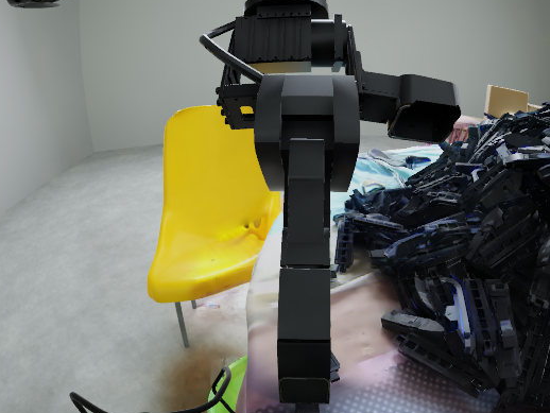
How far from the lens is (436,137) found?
0.225 meters

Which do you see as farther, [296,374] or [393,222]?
[393,222]

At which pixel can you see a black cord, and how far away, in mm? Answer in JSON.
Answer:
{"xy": [96, 410], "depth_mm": 158}

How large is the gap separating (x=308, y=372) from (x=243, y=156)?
115.9 centimetres

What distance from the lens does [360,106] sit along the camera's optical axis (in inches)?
8.39

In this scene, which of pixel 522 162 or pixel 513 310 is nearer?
pixel 513 310

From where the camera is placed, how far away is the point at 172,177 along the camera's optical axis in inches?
48.36

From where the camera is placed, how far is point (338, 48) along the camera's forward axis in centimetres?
22.0

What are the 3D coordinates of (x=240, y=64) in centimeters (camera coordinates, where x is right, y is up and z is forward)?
(-2.2, 8.5, 17.8)

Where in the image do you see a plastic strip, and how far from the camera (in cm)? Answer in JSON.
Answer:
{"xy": [453, 312], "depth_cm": 18.9}

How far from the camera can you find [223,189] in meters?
1.277

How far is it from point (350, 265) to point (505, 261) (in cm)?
14.9

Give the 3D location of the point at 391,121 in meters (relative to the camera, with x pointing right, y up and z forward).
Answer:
(0.086, 0.065, 0.223)

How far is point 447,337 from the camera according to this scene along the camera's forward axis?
174 mm

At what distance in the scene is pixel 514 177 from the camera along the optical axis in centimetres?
21.5

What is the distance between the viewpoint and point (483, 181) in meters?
0.233

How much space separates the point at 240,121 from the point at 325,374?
0.179 m

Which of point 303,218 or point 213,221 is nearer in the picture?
point 303,218

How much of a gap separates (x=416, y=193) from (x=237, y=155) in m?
1.008
